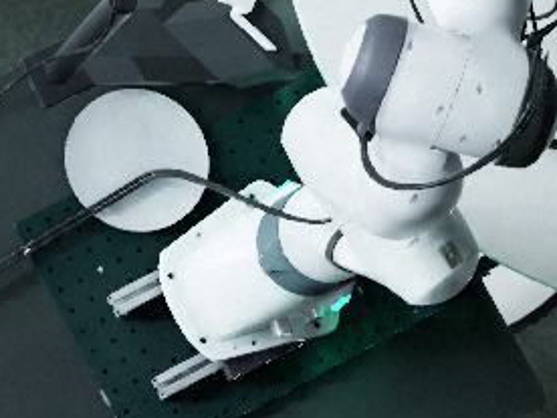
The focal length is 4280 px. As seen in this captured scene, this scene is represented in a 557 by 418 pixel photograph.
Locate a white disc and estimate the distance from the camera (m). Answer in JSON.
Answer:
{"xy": [112, 158], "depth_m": 4.783}

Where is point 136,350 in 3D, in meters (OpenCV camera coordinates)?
(-0.158, 0.157, 4.746)

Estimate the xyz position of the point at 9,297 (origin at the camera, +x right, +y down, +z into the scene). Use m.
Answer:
(-0.298, 0.098, 4.733)

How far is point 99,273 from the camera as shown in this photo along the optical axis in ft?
15.596

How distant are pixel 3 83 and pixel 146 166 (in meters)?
0.185

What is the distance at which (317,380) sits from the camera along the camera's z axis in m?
4.808

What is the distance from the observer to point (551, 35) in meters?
4.830

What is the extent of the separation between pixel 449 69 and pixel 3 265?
79.0 cm

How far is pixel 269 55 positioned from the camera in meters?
4.756

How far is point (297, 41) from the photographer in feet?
16.034

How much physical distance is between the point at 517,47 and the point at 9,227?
818mm

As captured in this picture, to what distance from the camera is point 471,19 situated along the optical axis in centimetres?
414.8

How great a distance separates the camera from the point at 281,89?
4856mm

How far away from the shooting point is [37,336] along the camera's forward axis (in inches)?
186.32
